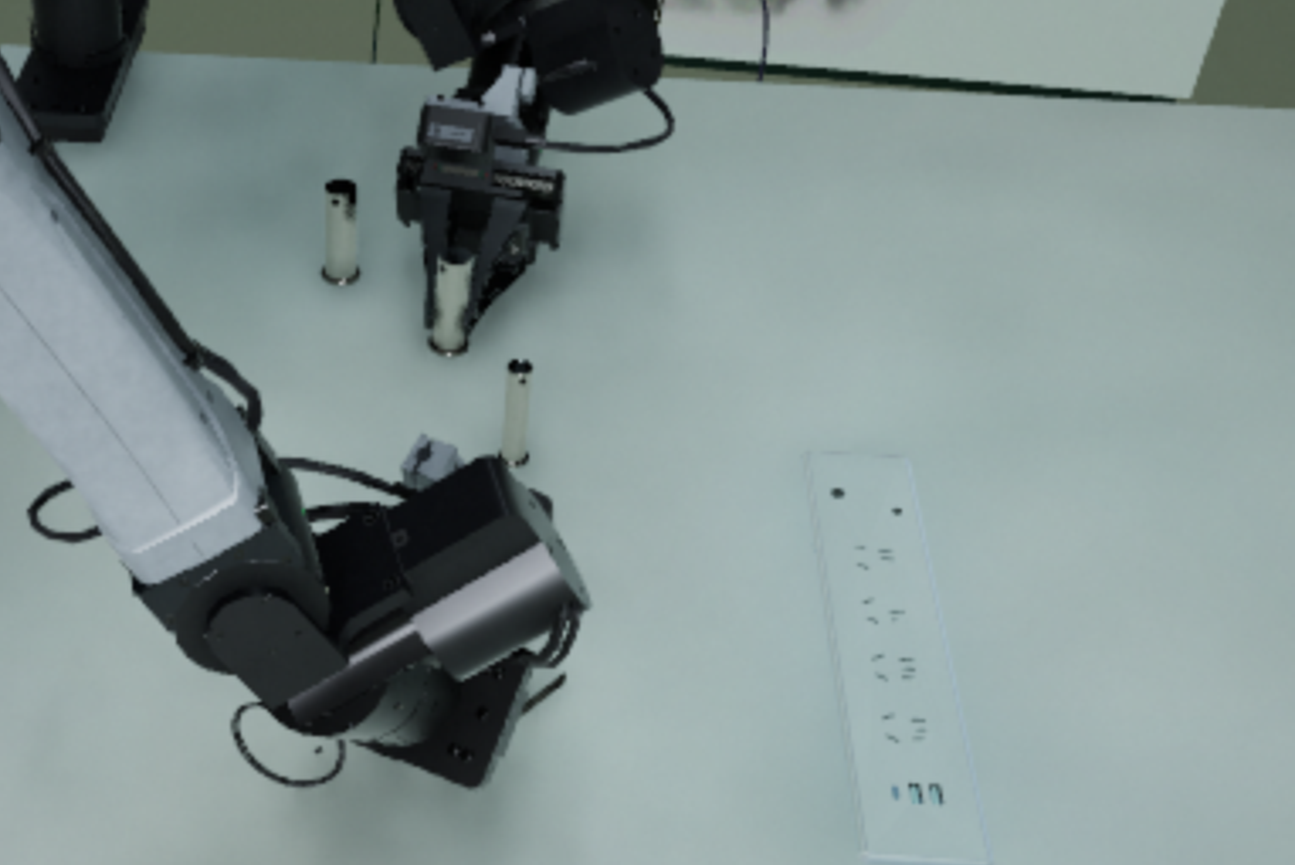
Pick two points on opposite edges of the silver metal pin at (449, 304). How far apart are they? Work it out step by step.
Real span: about 6.8 cm
Edges: (449, 247), (449, 355)
Span in pixels = 355 - 247 = 108 px
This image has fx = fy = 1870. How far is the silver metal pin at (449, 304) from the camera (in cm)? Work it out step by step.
Depth = focal length * real span / span in pixels = 1870 * 6.8 / 108 = 117.7 cm
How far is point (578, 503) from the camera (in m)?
1.03
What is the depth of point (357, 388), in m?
1.10
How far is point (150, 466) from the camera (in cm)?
62.1
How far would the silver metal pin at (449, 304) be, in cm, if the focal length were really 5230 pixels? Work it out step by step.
Depth = focal length * real span / span in pixels = 5230 * 6.8 / 108 = 329.3 cm
